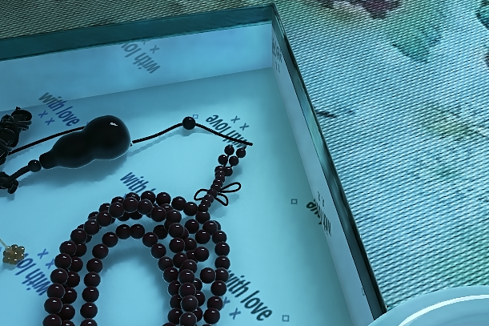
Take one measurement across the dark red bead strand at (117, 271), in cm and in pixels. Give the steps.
Physical span: about 5.9 cm
Endpoints: (53, 263), (227, 287)
Apparent span = sqrt((227 - 53)^2 + (287 - 263)^2) = 176 px
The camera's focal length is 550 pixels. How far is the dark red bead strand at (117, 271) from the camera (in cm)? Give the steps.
Distance = focal length * physical span / apparent span = 550 * 5.9 / 176 = 18.4 cm
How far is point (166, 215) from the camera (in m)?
0.20
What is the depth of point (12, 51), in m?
0.22
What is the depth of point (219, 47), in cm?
24.1
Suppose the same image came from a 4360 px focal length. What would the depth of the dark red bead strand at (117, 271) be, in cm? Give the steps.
Distance = focal length * physical span / apparent span = 4360 * 5.9 / 176 = 146.2 cm
